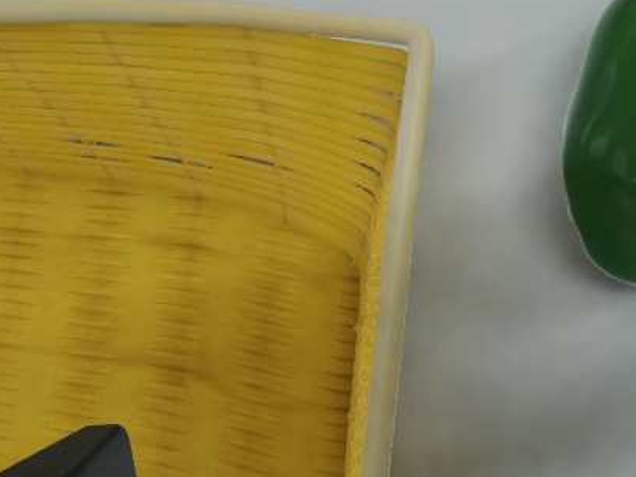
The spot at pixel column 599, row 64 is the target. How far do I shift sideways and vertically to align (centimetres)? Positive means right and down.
(+3.4, -1.5)
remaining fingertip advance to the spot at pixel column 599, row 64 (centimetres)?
17.0
